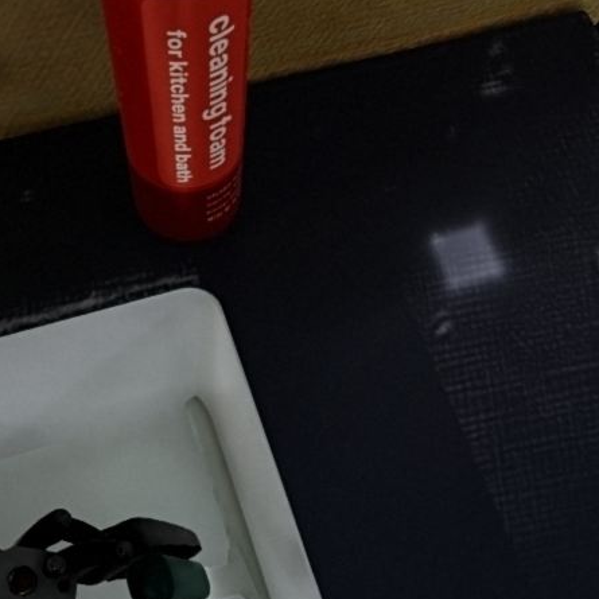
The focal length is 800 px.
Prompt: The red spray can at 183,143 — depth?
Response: Its depth is about 36.6 cm.

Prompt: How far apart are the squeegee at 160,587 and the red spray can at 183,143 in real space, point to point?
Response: About 19.3 cm apart.

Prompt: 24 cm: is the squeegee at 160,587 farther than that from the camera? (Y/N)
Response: Y.

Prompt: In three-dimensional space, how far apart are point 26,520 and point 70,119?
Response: Looks like 26.4 cm.

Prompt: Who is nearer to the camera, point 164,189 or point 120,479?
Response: That's point 164,189.

